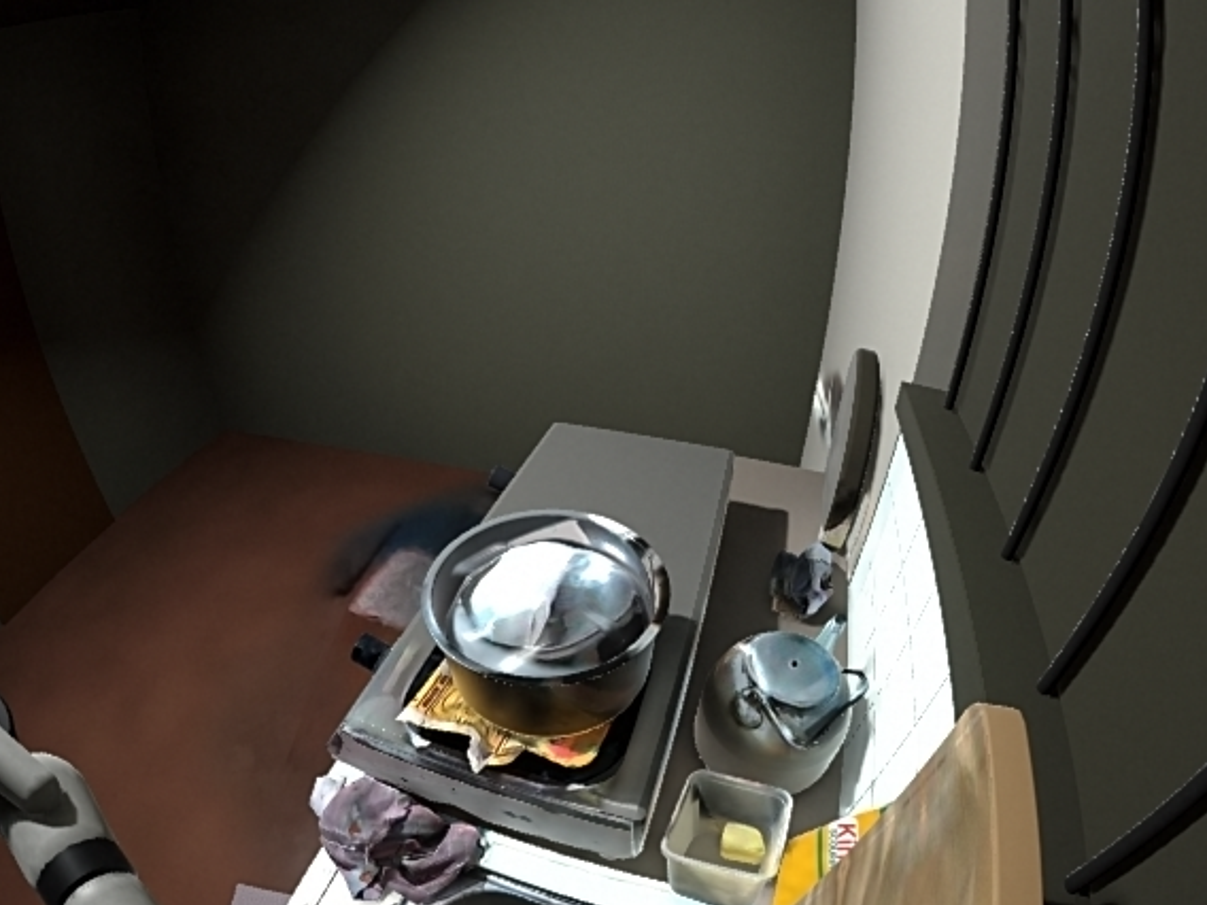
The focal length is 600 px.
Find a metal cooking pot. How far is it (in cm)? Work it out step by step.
Pixel: (515, 583)
Endpoints: (450, 670), (662, 564)
Apparent size = √((662 − 450)² + (670 − 564)²) = 237 px
True size ≈ 21.5 cm
Distance = focal length × true size ÷ apparent size = 600 × 21.5 ÷ 237 = 54.4 cm
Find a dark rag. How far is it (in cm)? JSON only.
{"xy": [802, 593], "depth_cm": 81.4}
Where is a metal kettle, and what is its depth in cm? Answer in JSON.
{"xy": [740, 727], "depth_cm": 57.6}
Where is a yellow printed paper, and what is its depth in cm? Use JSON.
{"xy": [430, 708], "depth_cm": 55.4}
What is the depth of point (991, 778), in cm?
13.1
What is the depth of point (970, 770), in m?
0.15
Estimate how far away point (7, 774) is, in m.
0.20
